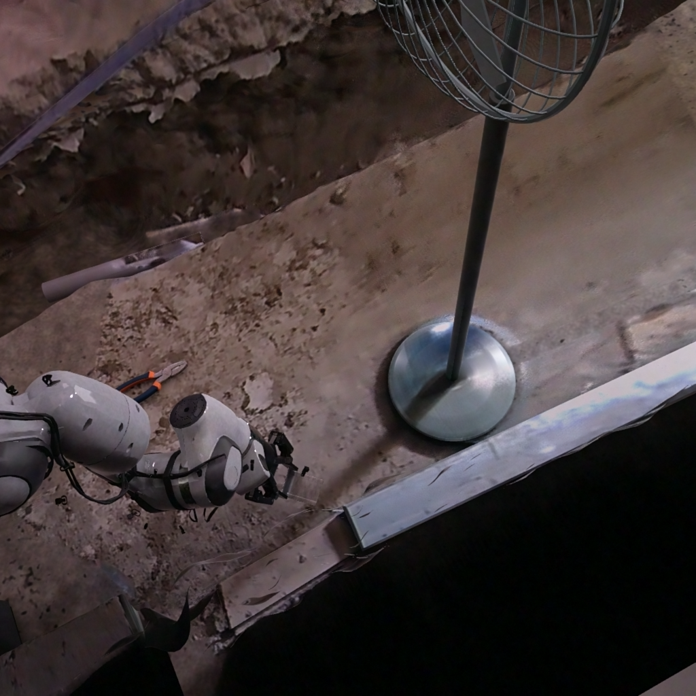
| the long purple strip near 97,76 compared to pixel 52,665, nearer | Pixel 52,665. |
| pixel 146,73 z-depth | 2.2 m. |
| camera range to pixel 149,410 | 1.7 m. |
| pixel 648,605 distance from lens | 1.5 m. |
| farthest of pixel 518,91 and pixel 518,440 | Pixel 518,91. |
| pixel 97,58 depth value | 2.1 m. |
